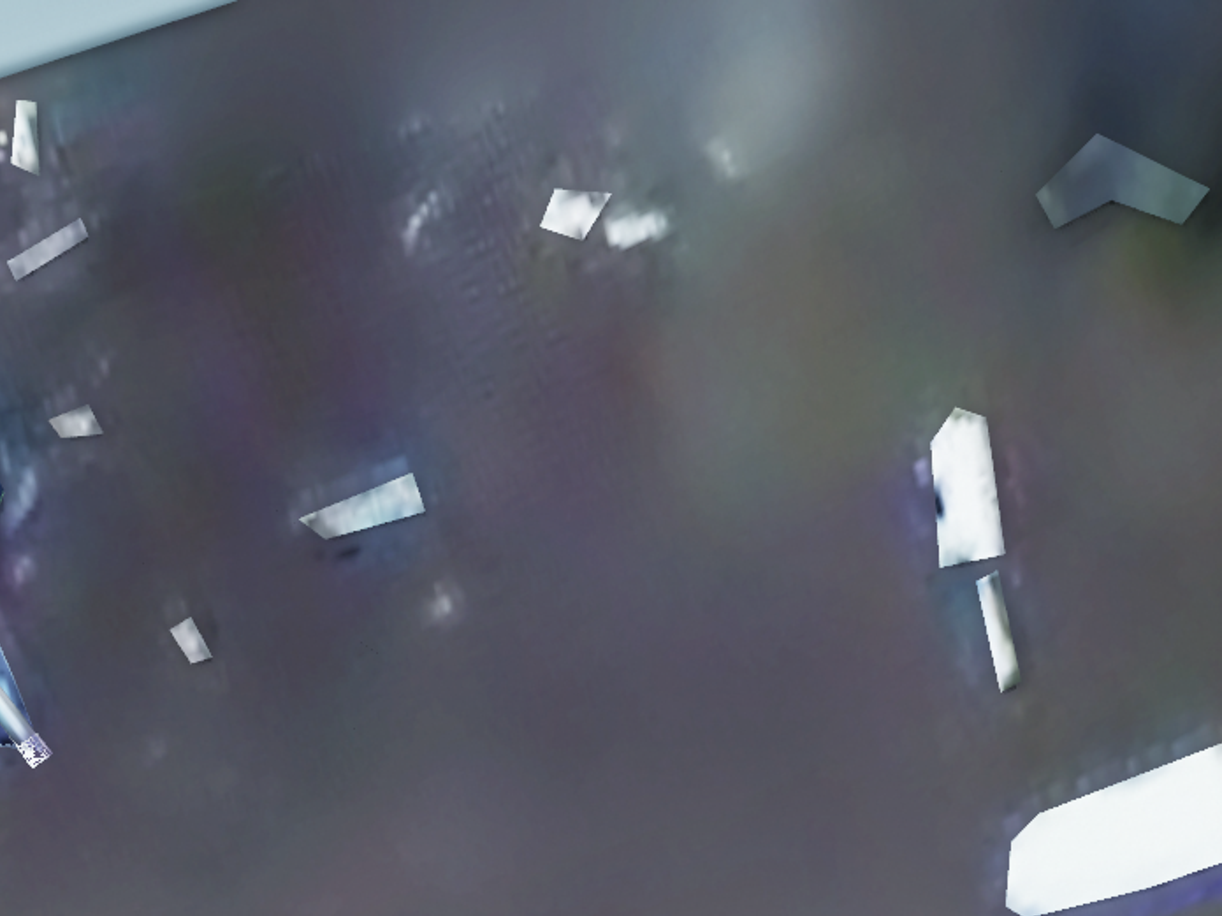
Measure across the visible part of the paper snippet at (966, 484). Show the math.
Physical span ≈ 3.0 cm
Opposite edges: (935, 489), (995, 481)
Span in the image = sqrt((995 - 935)^2 + (489 - 481)^2) = 61 px
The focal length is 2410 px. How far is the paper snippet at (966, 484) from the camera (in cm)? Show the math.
Depth = focal length * physical span / span in the image = 2410 * 3.0 / 61 = 118.5 cm
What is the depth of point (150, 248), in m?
1.413
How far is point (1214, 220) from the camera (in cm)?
127.7
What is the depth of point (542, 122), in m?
1.418
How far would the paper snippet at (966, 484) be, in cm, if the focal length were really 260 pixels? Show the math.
Depth = focal length * physical span / span in the image = 260 * 3.0 / 61 = 12.8 cm
